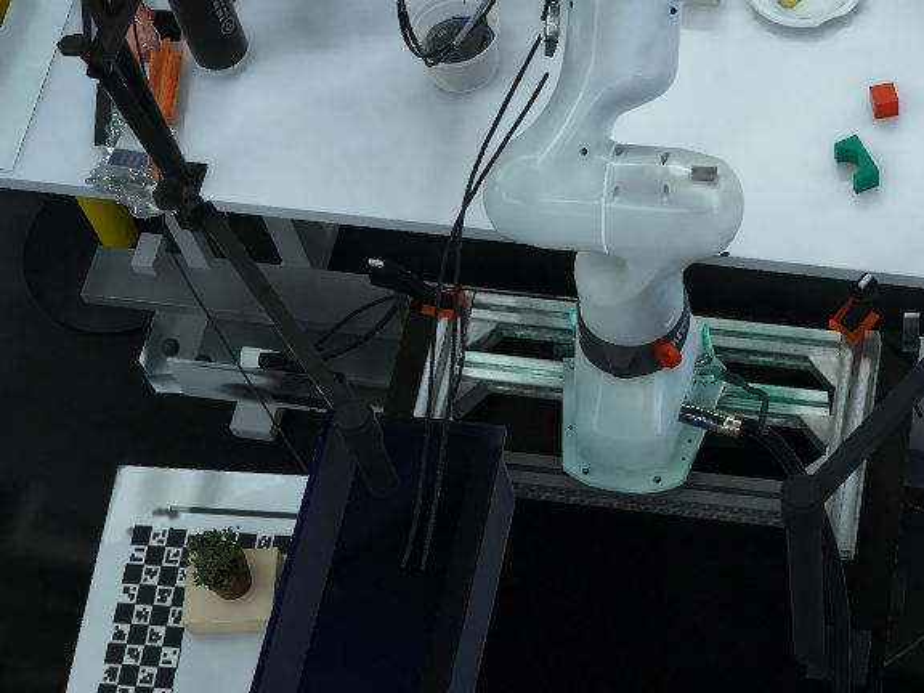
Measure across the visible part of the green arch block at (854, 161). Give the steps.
True span ≈ 6.7 cm
Opposite edges: (842, 140), (870, 187)
Apparent span = √((870 − 842)² + (187 − 140)²) = 55 px
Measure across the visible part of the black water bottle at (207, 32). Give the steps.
True span ≈ 7.2 cm
Opposite edges: (186, 43), (238, 19)
Apparent span = √((238 − 186)² + (43 − 19)²) = 57 px
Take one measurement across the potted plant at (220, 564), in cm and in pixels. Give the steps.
True span ≈ 5.4 cm
Opposite edges: (197, 570), (246, 559)
Apparent span = √((246 − 197)² + (570 − 559)²) = 50 px
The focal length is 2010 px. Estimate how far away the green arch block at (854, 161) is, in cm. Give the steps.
Depth = focal length × true span / apparent span = 2010 × 6.7 / 55 = 244.9 cm
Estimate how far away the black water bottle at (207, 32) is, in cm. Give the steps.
Depth = focal length × true span / apparent span = 2010 × 7.2 / 57 = 253.9 cm
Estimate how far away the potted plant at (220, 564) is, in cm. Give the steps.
Depth = focal length × true span / apparent span = 2010 × 5.4 / 50 = 217.1 cm
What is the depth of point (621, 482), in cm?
217.5
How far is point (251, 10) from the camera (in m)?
2.62
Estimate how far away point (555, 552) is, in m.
2.21
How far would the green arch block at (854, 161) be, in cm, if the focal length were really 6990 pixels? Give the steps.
Depth = focal length × true span / apparent span = 6990 × 6.7 / 55 = 851.5 cm
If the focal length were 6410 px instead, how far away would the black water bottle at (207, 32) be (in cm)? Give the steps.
Depth = focal length × true span / apparent span = 6410 × 7.2 / 57 = 809.7 cm
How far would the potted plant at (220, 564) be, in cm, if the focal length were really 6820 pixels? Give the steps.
Depth = focal length × true span / apparent span = 6820 × 5.4 / 50 = 736.6 cm
